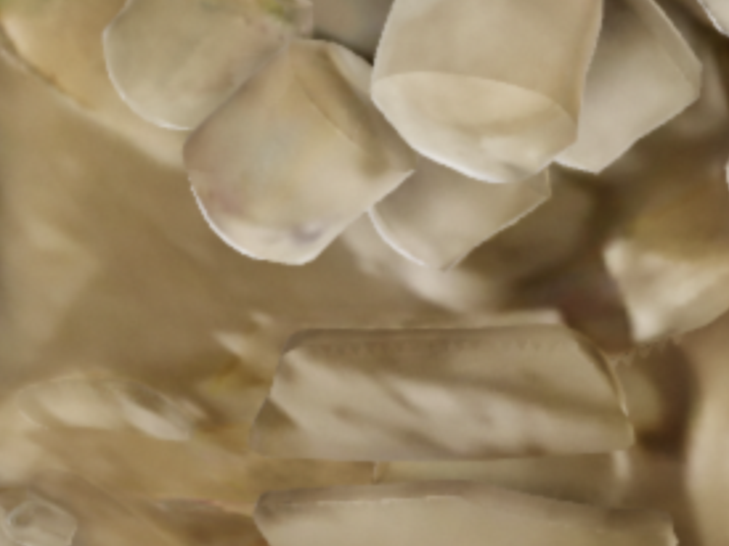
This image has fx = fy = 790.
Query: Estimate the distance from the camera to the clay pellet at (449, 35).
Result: around 0.140 m
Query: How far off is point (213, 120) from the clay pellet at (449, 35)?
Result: around 0.060 m
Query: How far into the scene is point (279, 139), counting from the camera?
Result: around 0.162 m
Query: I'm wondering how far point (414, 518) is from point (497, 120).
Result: around 0.145 m
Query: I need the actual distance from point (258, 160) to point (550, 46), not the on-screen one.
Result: around 0.064 m
